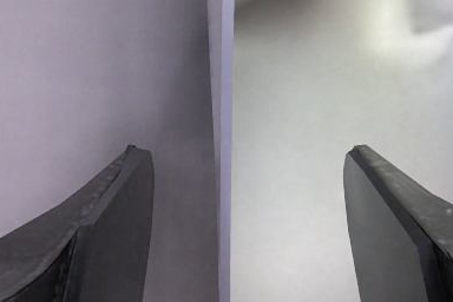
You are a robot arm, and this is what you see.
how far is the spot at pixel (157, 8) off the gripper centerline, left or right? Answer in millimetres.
20 mm left
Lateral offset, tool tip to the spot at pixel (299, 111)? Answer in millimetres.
25 mm right
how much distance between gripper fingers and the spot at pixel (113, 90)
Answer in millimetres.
approximately 36 mm
